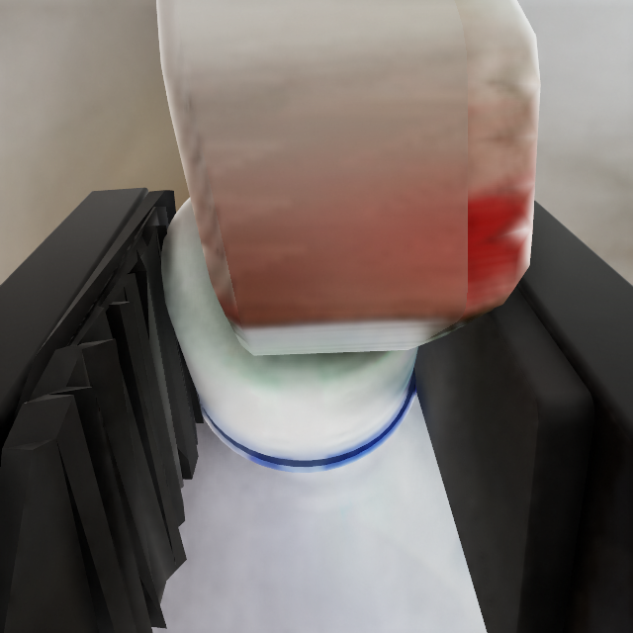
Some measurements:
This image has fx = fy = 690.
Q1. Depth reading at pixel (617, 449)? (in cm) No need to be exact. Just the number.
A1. 4

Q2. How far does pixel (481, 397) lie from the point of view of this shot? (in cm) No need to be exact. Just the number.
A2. 5

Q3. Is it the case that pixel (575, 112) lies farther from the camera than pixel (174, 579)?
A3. Yes

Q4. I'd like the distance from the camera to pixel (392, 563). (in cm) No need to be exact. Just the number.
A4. 9

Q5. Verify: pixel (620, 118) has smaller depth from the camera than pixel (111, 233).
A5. No

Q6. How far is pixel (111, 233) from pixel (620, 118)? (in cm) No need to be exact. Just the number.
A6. 17

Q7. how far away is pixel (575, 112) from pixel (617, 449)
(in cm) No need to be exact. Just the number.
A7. 19

